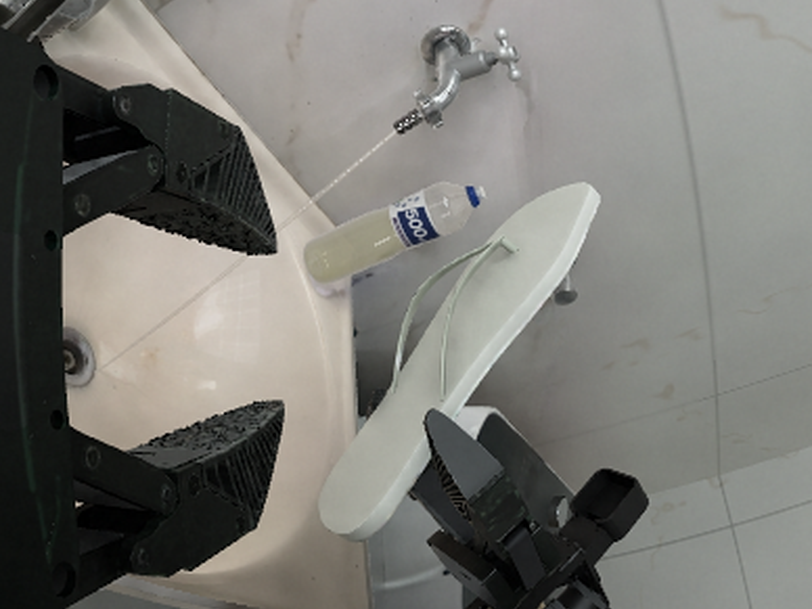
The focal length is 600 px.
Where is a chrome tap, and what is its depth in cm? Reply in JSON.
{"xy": [455, 51], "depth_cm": 53.1}
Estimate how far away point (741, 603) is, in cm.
155.6
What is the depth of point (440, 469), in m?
0.315
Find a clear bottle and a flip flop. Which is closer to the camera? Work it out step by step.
Clear bottle: pixel (392, 239), depth: about 65.6 cm
Flip flop: pixel (396, 463), depth: about 32.1 cm
Depths: 32.1 < 65.6
Answer: flip flop
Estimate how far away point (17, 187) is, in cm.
6.1
